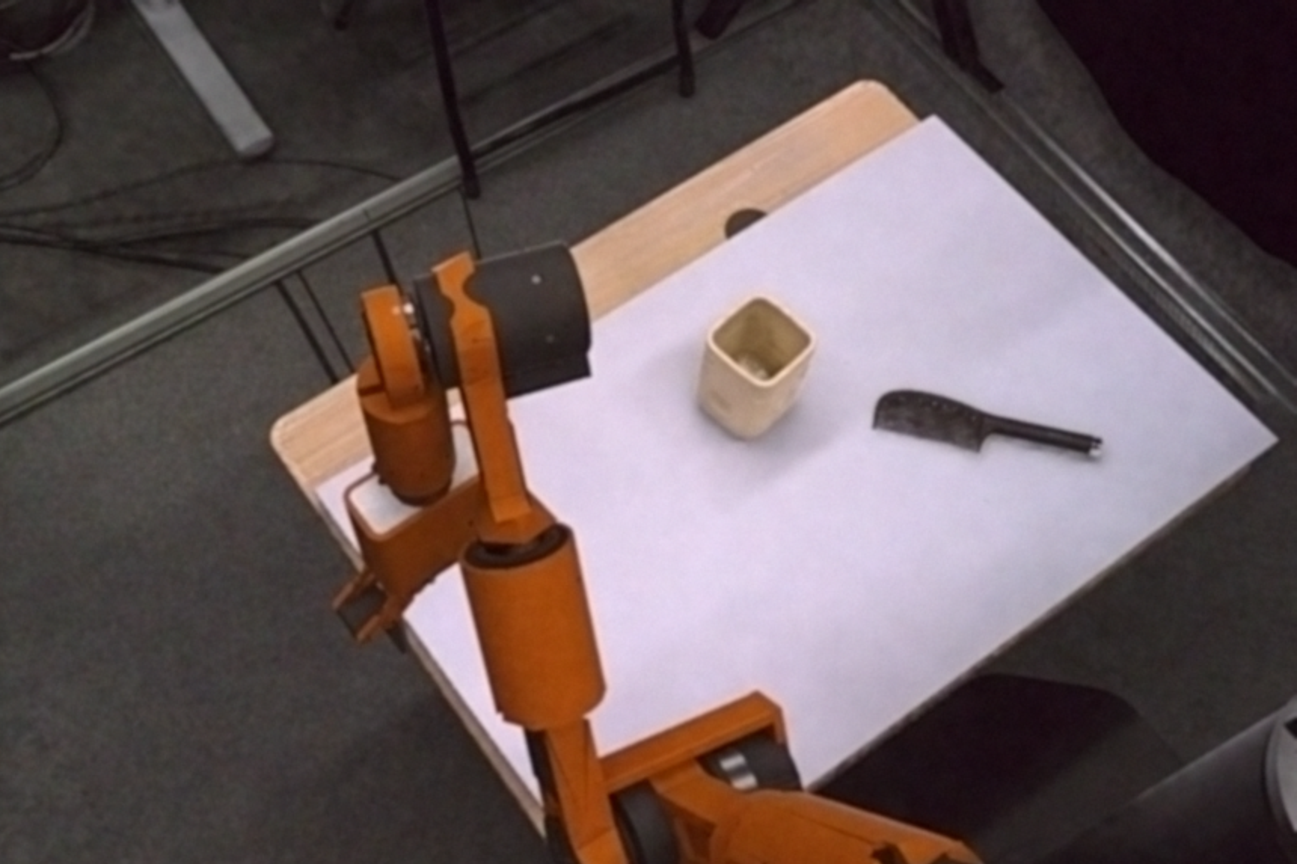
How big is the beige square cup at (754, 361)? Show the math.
Physical span ≈ 12.5 cm
Edge pixels: (711, 414), (794, 315)
Span in the image = √((794 − 711)² + (414 − 315)²) = 129 px
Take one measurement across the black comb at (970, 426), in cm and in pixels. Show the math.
Physical span ≈ 21.3 cm
Edge pixels: (876, 405), (1096, 455)
Span in the image = √((1096 − 876)² + (455 − 405)²) = 226 px
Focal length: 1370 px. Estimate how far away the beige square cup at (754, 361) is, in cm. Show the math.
Depth = focal length × physical span ÷ span in the image = 1370 × 12.5 ÷ 129 = 132.8 cm
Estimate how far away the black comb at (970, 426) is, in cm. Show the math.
Depth = focal length × physical span ÷ span in the image = 1370 × 21.3 ÷ 226 = 129.1 cm
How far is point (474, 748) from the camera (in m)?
1.88
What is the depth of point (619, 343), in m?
1.40
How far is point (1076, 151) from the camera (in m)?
2.27
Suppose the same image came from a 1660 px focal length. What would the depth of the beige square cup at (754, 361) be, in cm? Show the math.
Depth = focal length × physical span ÷ span in the image = 1660 × 12.5 ÷ 129 = 160.9 cm
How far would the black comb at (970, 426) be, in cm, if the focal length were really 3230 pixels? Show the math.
Depth = focal length × physical span ÷ span in the image = 3230 × 21.3 ÷ 226 = 304.4 cm
